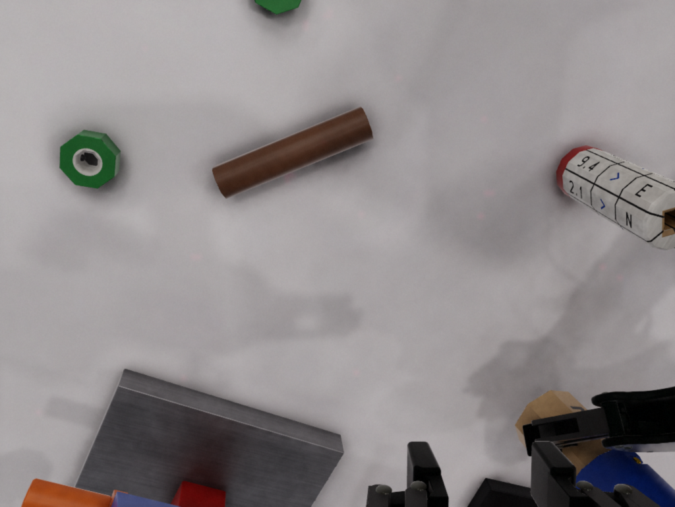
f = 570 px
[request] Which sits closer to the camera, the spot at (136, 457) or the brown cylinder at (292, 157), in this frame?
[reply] brown cylinder at (292, 157)
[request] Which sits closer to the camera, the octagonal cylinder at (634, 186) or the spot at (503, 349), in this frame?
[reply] octagonal cylinder at (634, 186)
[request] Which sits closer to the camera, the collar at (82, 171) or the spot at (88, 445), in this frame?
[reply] collar at (82, 171)
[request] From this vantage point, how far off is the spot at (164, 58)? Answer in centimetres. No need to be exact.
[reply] 28
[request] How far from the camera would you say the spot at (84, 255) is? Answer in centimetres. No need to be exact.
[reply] 31
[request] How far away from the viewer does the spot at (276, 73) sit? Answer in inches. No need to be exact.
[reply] 11
